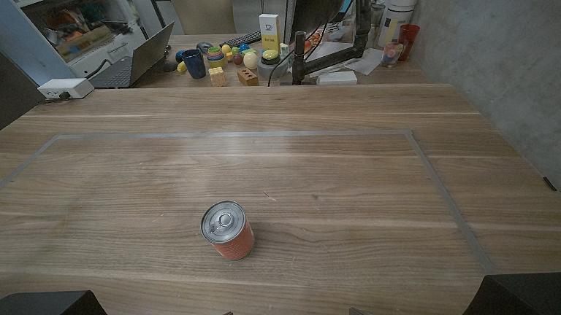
1. The multicoloured jar at <391, 51> — depth in cm? Number only.
84.6
2. The black laptop at <142, 57> — depth in cm? Number only.
83.0
3. The red cup at <405, 30> — depth in cm? Number only.
84.4
4. The soup can at <239, 238> — depth in cm? Number only.
29.4
5. Pixel <394, 161> — depth in cm? Number only.
48.2
6. The dark blue cup at <191, 63> — depth in cm? Number only.
85.7
7. For this image, determine the depth of the white power box at <82, 90>. Report lengths in cm. Number only.
73.2
